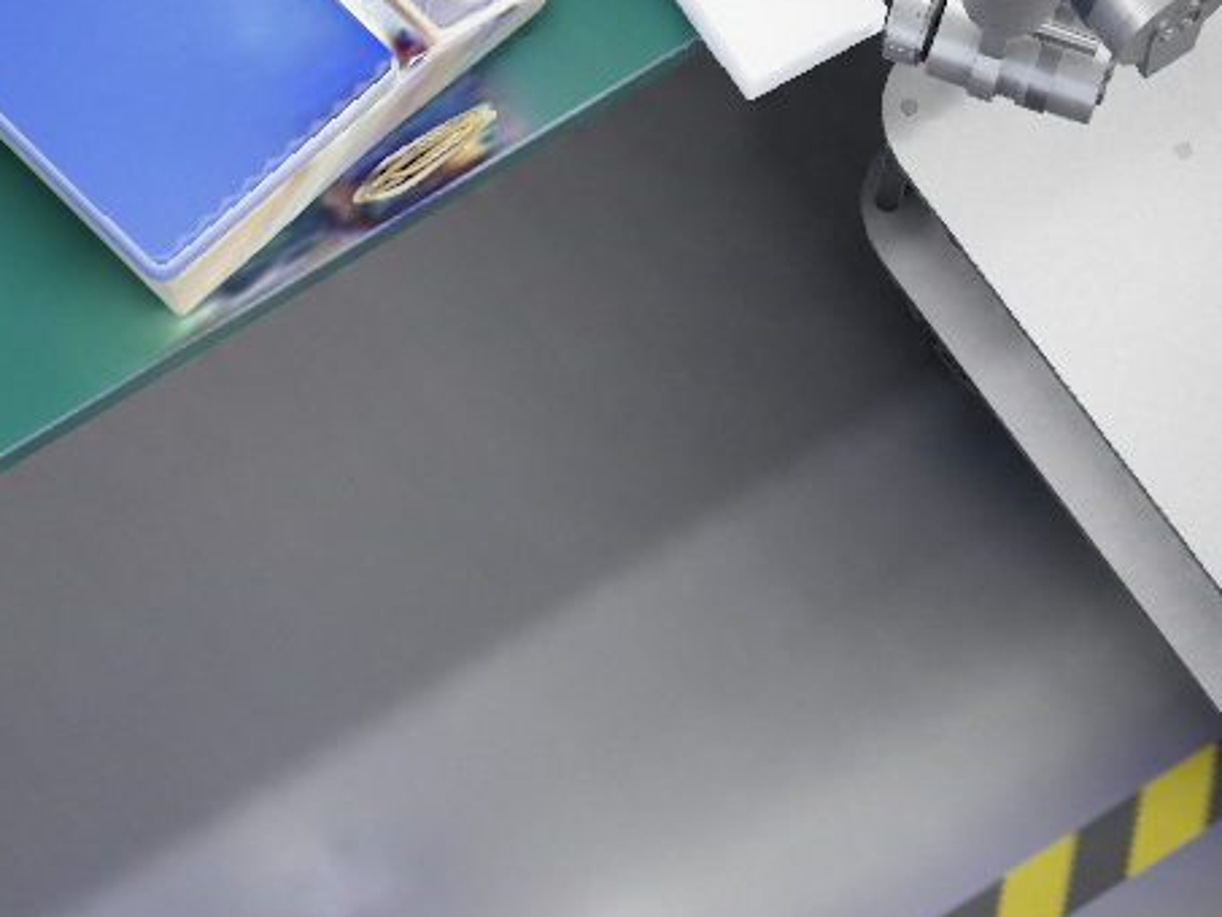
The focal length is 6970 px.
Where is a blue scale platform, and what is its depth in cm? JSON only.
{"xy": [103, 12], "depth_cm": 449.6}
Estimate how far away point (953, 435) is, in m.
5.299
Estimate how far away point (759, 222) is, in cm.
536.6
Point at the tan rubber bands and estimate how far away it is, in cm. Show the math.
Location: (449, 136)
Edges: (354, 201), (491, 110)
Size in the image = √((491 - 354)² + (201 - 110)²) = 164 px
True size ≈ 11.2 cm
Depth = focal length × true size / size in the image = 6970 × 11.2 / 164 = 476.0 cm
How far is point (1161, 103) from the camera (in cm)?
494.7
